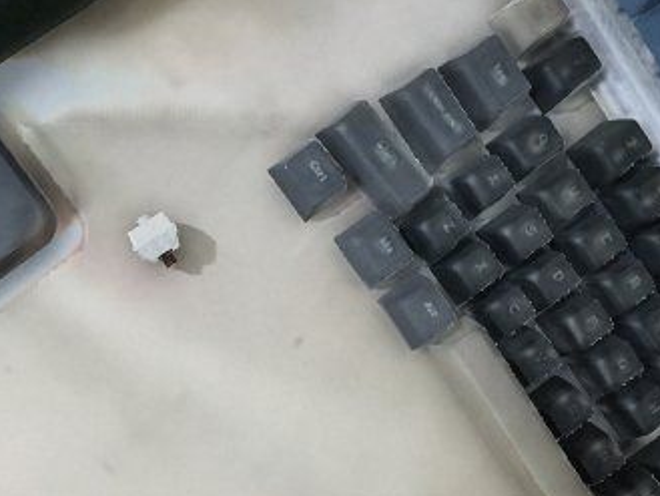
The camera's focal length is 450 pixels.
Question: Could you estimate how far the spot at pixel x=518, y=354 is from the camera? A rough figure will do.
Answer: I'd estimate 17 cm.

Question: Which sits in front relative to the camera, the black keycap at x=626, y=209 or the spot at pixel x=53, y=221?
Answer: The spot at pixel x=53, y=221 is the nearer one.

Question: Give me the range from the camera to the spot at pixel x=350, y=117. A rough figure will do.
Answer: Somewhere near 16 cm.

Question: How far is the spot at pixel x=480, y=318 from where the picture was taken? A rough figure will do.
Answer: Roughly 17 cm from the viewpoint.

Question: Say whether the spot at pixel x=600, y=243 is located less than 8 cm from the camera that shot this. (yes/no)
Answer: no

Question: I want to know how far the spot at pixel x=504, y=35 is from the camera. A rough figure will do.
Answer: About 19 cm.

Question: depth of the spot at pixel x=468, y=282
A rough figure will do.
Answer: That's 17 cm.

